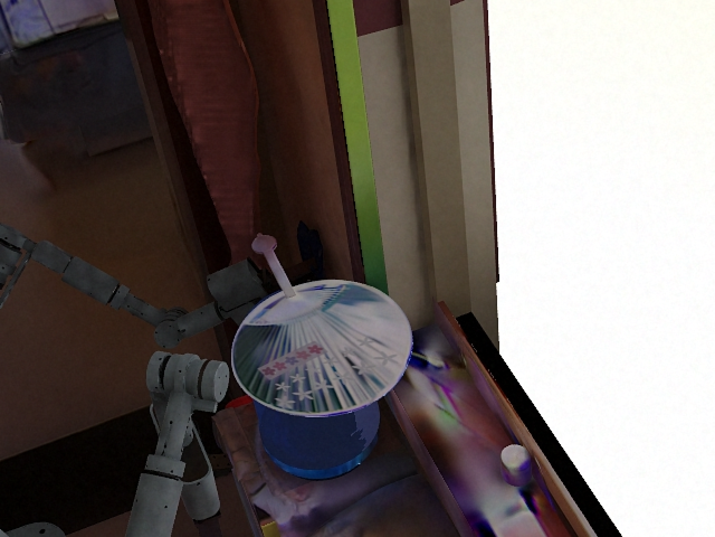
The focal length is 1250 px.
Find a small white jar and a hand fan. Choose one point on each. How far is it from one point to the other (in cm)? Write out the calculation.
Small white jar: pixel (520, 467), depth ≈ 179.9 cm
Hand fan: pixel (363, 347), depth ≈ 188.0 cm
Offset in the image plane ≈ 28.0 cm
Depth offset = 188.0 - 179.9 = 8.1 cm
Total distance = √(offset in the image plane² + depth offset²) = √(28.0² + 8.1²) = 29.1 cm
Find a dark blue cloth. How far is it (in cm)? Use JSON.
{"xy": [311, 238], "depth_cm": 229.5}
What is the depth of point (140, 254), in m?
3.726
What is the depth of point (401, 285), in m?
2.015
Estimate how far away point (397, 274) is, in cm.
199.5
